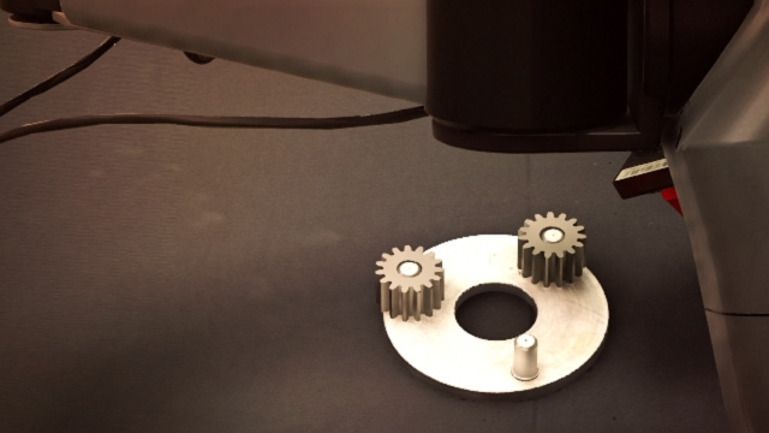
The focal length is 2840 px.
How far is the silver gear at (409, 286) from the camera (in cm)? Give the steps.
Real span ~ 4.4 cm
Endpoints: (409, 245), (409, 316)
Span in pixels = 316 - 245 = 71 px
Depth = focal length * real span / span in pixels = 2840 * 4.4 / 71 = 176.0 cm
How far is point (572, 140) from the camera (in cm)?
121.4
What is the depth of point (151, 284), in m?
1.761
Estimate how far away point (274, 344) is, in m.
1.721
